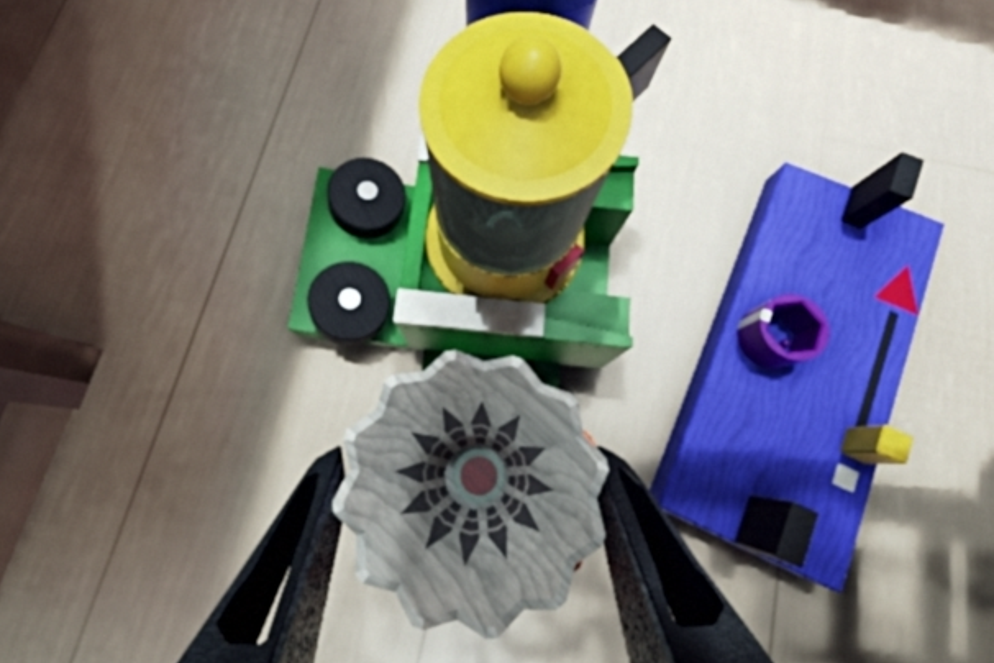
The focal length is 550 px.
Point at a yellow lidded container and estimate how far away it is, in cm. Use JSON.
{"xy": [532, 127], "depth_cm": 18.0}
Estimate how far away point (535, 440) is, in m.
0.159
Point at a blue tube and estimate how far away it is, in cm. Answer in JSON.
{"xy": [568, 0], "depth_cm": 26.0}
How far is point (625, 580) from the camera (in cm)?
11.5
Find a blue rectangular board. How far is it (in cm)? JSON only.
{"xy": [794, 306], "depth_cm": 31.9}
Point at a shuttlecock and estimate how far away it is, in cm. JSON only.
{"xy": [499, 450], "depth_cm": 18.9}
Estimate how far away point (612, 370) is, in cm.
36.0
